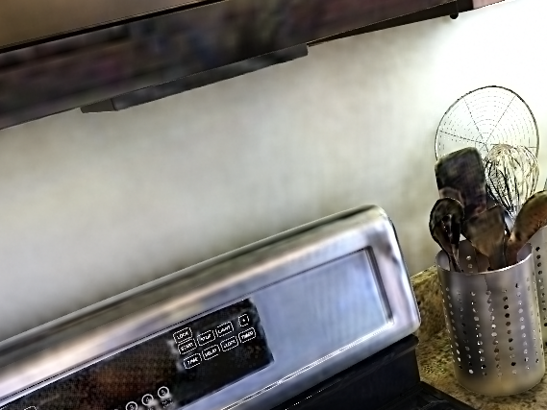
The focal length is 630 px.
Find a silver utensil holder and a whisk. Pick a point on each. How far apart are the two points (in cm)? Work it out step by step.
Silver utensil holder: at (523, 315), depth ≈ 77.5 cm
Whisk: at (512, 218), depth ≈ 86.6 cm
Offset across the image ≈ 13.0 cm
Depth offset = 86.6 − 77.5 = 9.1 cm
Total distance = √(offset across the image² + depth offset²) = √(13.0² + 9.1²) = 15.9 cm
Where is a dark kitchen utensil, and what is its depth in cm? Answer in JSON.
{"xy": [441, 226], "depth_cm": 77.3}
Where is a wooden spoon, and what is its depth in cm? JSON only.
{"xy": [528, 217], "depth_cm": 80.0}
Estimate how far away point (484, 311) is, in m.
0.77
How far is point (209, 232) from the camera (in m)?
0.81
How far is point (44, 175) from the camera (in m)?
0.70
